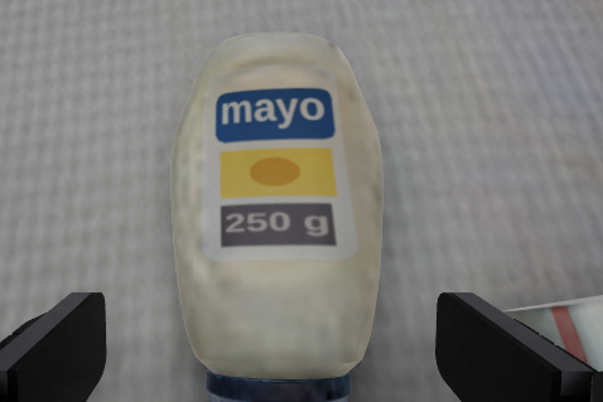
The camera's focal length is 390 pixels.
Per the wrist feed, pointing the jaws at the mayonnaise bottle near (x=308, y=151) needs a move up.
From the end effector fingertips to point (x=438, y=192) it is 10.0 cm.
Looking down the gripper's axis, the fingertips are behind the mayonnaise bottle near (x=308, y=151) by 2.3 cm.
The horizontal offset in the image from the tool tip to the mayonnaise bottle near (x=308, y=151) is 1.4 cm to the right.
